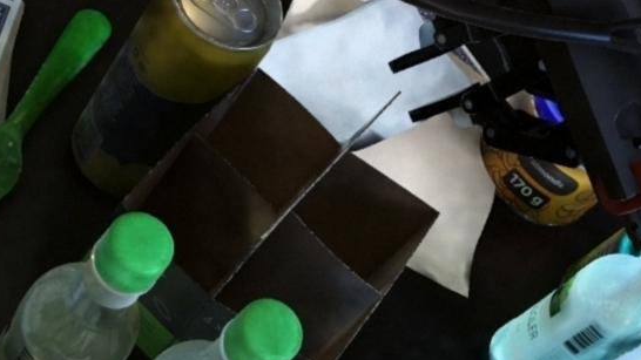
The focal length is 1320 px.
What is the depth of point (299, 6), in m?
0.814
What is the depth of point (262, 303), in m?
0.495
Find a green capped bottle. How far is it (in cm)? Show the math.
Position in the image: (580, 325)
Endpoints: (567, 281), (620, 356)
Size in pixels = sqrt((620 - 567)^2 + (356 - 281)^2) = 92 px
True size ≈ 4.6 cm
Depth = focal length * true size / size in pixels = 1320 * 4.6 / 92 = 66.0 cm
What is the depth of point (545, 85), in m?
0.661
